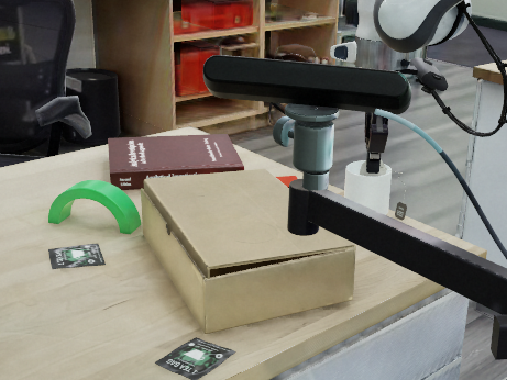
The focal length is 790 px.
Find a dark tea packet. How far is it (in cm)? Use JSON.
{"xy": [59, 259], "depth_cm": 116.6}
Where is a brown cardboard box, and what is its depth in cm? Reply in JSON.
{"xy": [237, 249], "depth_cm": 102.2}
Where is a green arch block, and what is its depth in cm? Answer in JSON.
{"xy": [131, 213], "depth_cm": 126.9}
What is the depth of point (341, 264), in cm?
106.3
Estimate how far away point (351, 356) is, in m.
1.09
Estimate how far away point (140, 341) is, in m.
0.98
